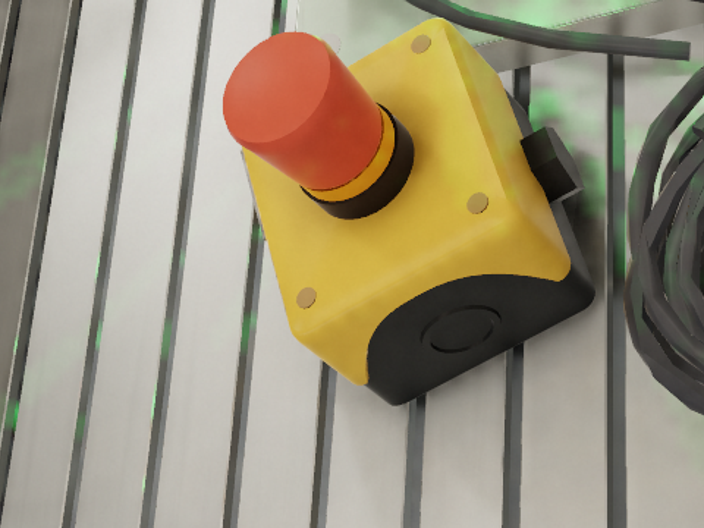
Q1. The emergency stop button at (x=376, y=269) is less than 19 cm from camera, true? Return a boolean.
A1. false

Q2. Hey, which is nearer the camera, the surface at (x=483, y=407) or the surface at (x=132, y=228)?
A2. surface at (x=483, y=407)

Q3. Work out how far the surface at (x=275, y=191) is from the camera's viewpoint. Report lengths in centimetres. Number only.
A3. 48.6

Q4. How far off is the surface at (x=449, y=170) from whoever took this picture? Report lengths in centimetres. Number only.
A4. 45.8

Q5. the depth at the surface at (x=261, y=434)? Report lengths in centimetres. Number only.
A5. 52.5

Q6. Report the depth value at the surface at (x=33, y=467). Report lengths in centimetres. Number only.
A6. 56.5

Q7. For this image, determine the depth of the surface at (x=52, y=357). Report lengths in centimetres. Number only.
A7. 58.2

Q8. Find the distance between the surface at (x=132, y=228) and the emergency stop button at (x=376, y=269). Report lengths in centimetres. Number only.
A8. 15.3

